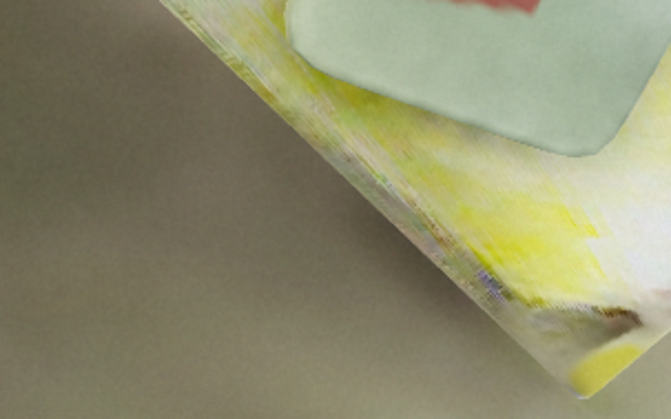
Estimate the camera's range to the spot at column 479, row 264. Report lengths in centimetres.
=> approx. 22.2 centimetres
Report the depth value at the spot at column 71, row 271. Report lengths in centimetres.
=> approx. 103.7 centimetres
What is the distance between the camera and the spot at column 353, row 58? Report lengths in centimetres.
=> approx. 17.4 centimetres
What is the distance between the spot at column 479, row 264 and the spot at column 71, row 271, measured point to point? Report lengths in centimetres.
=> approx. 87.8 centimetres
